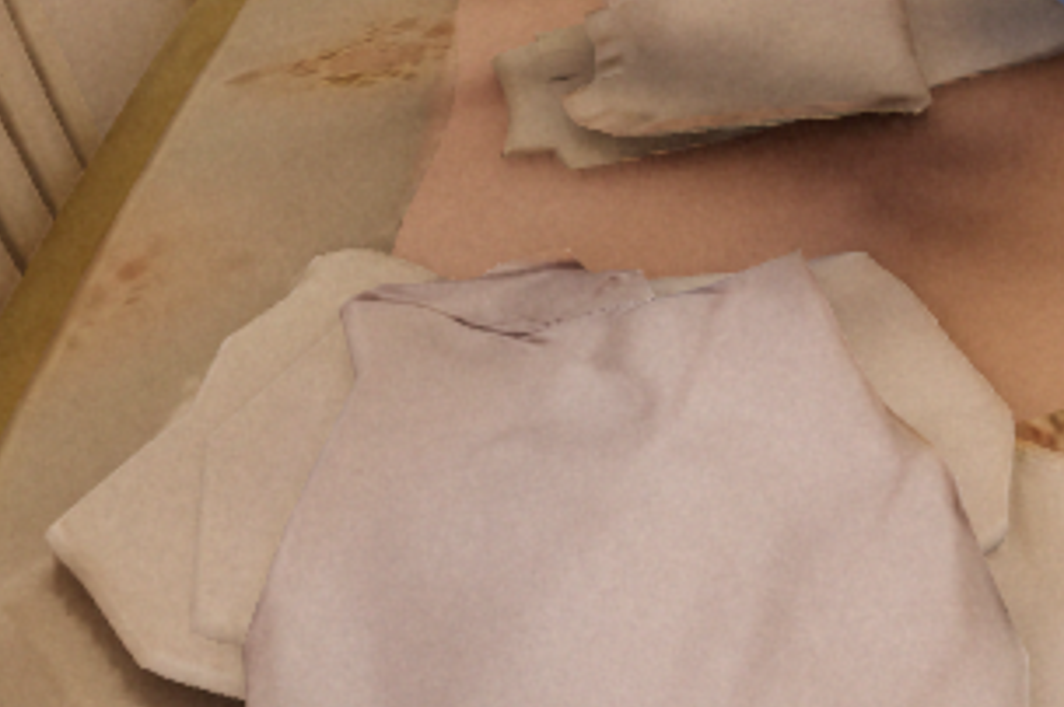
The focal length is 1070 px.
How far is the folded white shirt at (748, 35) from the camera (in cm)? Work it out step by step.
Actual span ≈ 25.8 cm
Opposite edges: (595, 49), (909, 21)
Span in the image = sqrt((909 - 595)^2 + (49 - 21)^2) = 315 px
Depth = focal length * actual span / span in the image = 1070 * 25.8 / 315 = 87.6 cm
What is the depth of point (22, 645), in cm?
51.0
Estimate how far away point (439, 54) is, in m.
0.98
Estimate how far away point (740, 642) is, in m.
0.41
